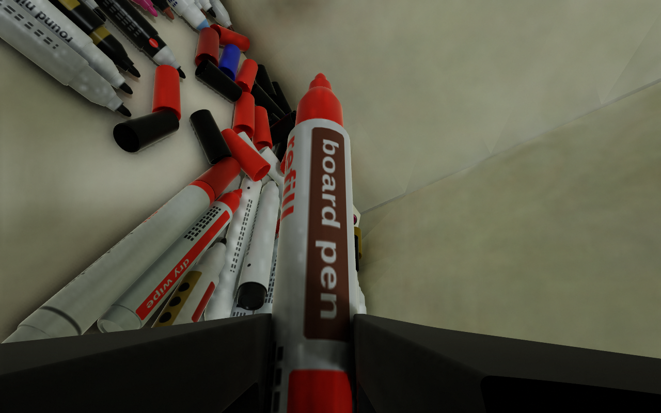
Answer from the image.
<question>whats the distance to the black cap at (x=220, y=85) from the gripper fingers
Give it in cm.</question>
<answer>25.3 centimetres.</answer>
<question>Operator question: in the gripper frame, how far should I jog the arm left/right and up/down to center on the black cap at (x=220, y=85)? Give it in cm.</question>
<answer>Left: 8.5 centimetres and up: 10.2 centimetres.</answer>
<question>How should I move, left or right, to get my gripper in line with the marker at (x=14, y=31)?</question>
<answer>Left.</answer>
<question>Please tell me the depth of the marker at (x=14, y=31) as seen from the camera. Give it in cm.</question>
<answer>15.5 centimetres.</answer>
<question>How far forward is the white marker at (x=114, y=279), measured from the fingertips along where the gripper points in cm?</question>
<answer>7.2 centimetres.</answer>
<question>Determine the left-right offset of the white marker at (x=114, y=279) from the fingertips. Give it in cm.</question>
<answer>Left: 8.7 centimetres.</answer>
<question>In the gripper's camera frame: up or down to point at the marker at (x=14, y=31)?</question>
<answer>Up.</answer>
